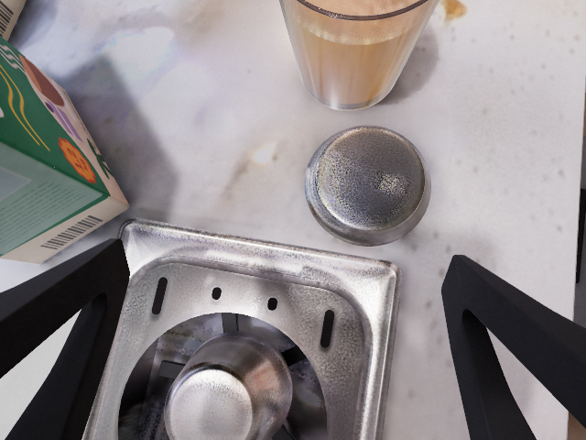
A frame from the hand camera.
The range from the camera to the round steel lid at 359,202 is 8.7 inches.
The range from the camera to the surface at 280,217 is 9.4 inches.
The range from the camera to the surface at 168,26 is 10.5 inches.
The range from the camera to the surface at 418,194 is 8.7 inches.
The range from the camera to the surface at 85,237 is 9.6 inches.
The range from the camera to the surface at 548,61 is 9.7 inches.
